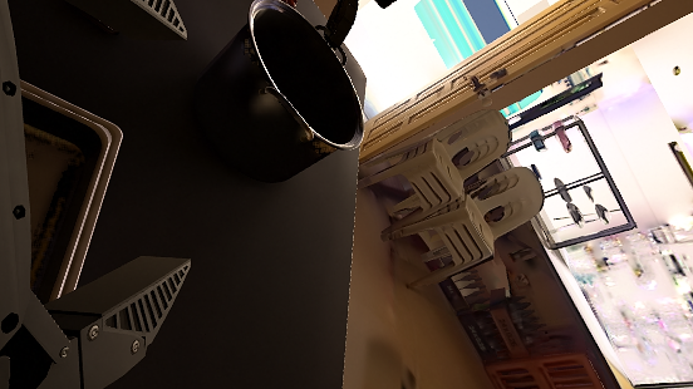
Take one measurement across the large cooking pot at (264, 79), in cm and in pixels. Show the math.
Actual span ≈ 23.2 cm
Opposite edges: (243, 26), (308, 166)
Apparent span = √((308 - 243)² + (166 - 26)²) = 154 px
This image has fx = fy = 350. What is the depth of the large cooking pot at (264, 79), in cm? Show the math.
Depth = focal length · actual span / apparent span = 350 · 23.2 / 154 = 52.7 cm
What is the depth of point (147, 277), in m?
0.155
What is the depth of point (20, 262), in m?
0.072
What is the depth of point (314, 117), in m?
0.733
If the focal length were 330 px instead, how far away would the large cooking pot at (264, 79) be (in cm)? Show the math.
Depth = focal length · actual span / apparent span = 330 · 23.2 / 154 = 49.7 cm
